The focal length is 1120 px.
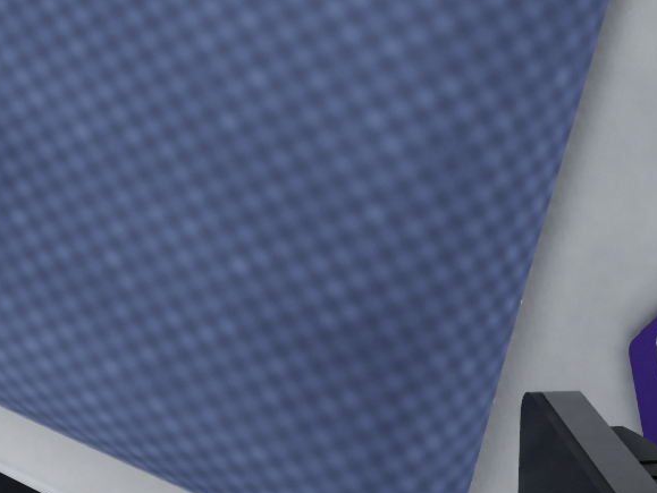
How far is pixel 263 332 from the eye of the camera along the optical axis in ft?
0.73

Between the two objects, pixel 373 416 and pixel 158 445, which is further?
pixel 158 445

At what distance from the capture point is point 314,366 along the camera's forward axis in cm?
22.0

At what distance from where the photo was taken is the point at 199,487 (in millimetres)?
242

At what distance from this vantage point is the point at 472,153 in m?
0.20

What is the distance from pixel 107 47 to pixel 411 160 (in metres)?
0.07

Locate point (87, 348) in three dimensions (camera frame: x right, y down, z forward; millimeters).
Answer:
(-52, 22, 240)

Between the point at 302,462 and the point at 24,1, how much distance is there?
0.11 metres

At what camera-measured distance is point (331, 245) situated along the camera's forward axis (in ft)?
0.70

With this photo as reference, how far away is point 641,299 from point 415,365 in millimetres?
48

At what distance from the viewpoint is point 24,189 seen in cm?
23.8

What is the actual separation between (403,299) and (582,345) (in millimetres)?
43

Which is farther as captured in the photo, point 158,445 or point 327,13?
point 158,445

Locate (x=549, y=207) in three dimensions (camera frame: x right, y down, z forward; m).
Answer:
(0.044, -0.008, 0.226)

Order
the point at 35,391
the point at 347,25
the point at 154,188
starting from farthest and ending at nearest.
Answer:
the point at 35,391
the point at 154,188
the point at 347,25

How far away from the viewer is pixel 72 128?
23.0 centimetres

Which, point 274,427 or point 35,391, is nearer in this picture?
point 274,427

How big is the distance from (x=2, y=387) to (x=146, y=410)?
1.55 inches

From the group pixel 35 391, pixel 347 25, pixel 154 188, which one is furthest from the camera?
pixel 35 391

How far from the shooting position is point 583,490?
0.12 m

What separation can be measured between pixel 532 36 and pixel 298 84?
1.73 inches

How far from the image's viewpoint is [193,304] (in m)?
0.23

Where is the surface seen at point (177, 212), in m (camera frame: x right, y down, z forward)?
(-0.031, -0.007, 0.225)
